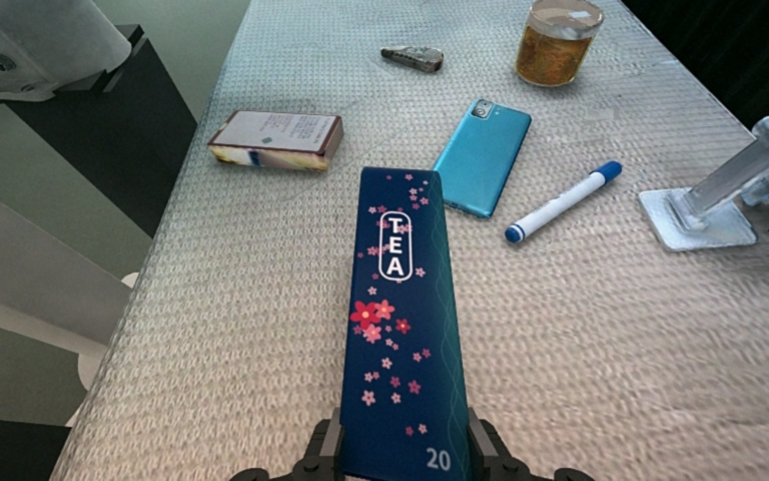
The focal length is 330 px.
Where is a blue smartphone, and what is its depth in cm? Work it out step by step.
Position in the image: (470, 169)
Edges: (447, 143), (511, 170)
Size in pixels = √((511 - 447)² + (170 - 143)²) = 69 px
Actual size ≈ 6.9 cm
Depth = focal length · actual size / size in pixels = 330 · 6.9 / 69 = 33.0 cm
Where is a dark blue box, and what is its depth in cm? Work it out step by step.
Position in the image: (398, 357)
Edges: (347, 327), (457, 321)
Size in pixels = √((457 - 347)² + (327 - 321)²) = 110 px
Actual size ≈ 5.3 cm
Depth = focal length · actual size / size in pixels = 330 · 5.3 / 110 = 15.9 cm
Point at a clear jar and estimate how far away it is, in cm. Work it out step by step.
Position in the image: (545, 59)
Edges: (517, 50), (581, 63)
Size in pixels = √((581 - 517)² + (63 - 50)²) = 65 px
Actual size ≈ 7.4 cm
Depth = focal length · actual size / size in pixels = 330 · 7.4 / 65 = 37.6 cm
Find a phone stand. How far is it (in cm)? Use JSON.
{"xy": [683, 208], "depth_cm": 27.2}
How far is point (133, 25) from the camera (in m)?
0.486
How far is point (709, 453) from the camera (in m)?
0.193
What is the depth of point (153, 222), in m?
0.635
